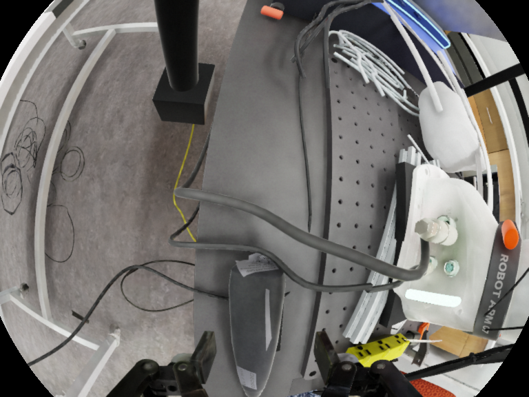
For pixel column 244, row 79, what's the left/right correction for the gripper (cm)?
left: 2.3 cm
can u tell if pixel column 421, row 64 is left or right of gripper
right
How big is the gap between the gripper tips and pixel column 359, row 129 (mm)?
247 mm
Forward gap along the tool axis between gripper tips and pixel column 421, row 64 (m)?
0.041 m
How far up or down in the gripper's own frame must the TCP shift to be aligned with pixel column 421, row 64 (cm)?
up: 29.9 cm
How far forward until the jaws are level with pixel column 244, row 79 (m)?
0.068 m
